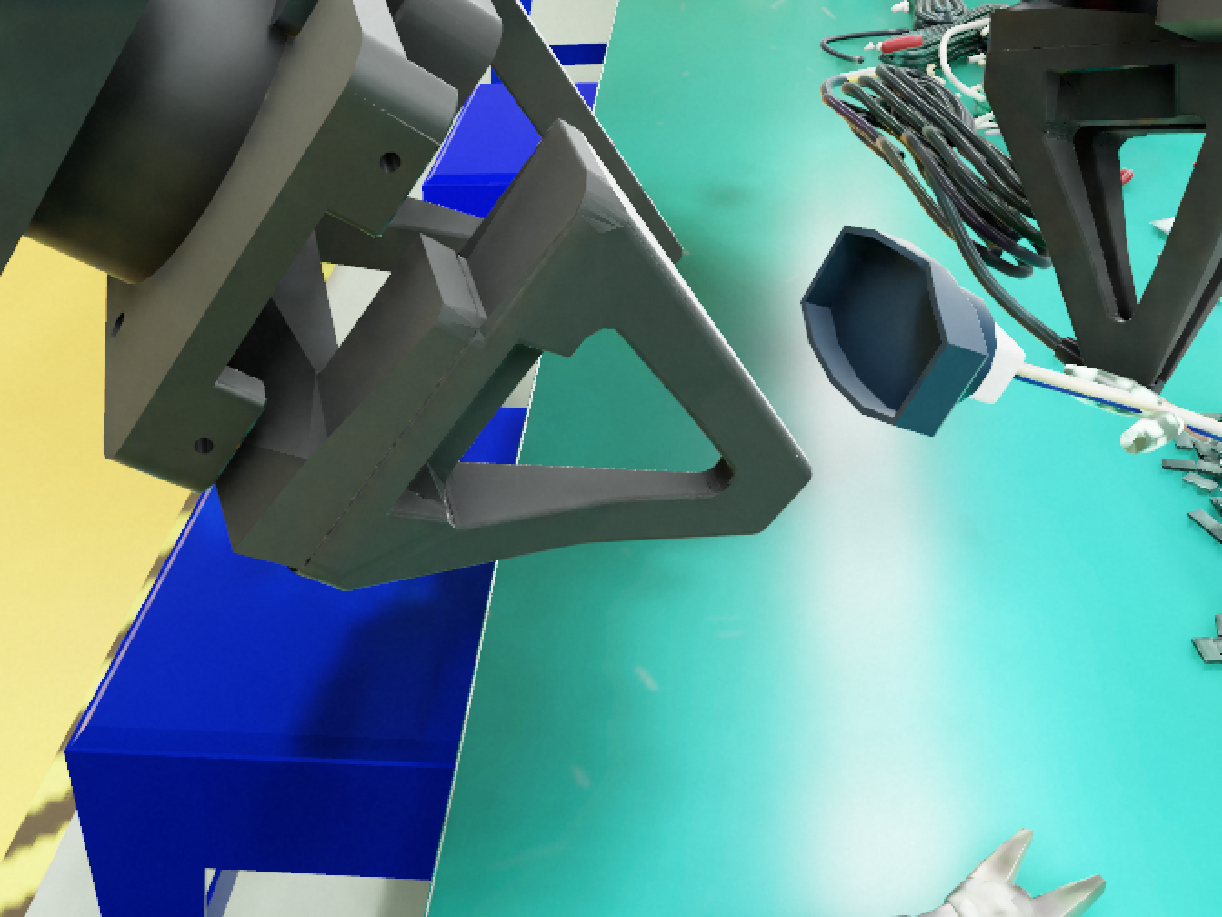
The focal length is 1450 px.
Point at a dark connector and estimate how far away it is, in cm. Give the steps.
Location: (886, 317)
Edge pixels: (844, 396), (942, 265)
Span in pixels = √((942 - 844)² + (396 - 265)²) = 164 px
Real span ≈ 3.2 cm
Distance from the camera = focal length × real span / span in pixels = 1450 × 3.2 / 164 = 28.3 cm
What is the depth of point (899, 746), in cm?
41.0
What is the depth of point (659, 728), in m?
0.421
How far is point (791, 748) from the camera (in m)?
0.412
